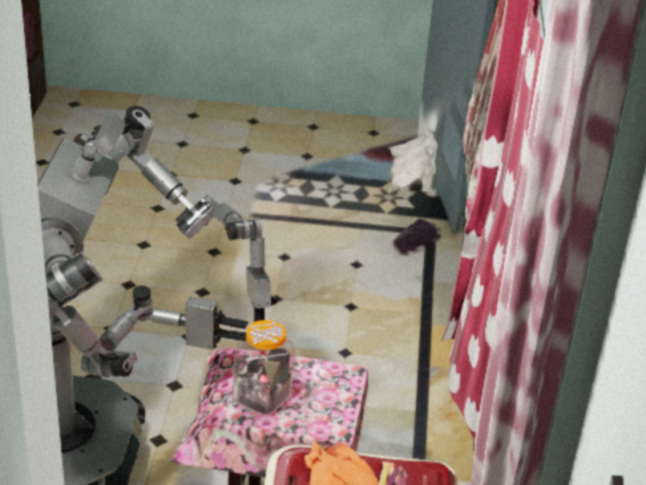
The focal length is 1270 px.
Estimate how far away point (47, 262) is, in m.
3.206
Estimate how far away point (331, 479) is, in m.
3.024
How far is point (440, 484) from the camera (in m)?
3.036
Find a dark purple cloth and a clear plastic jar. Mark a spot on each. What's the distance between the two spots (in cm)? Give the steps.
Dark purple cloth: pixel (407, 249), depth ≈ 547.3 cm
Clear plastic jar: pixel (266, 376), depth ≈ 357.1 cm
Difference across the image ≈ 71.9 cm
Depth difference = 547.3 − 357.1 = 190.2 cm
Total distance = √(difference across the image² + depth difference²) = √(71.9² + 190.2²) = 203.3 cm
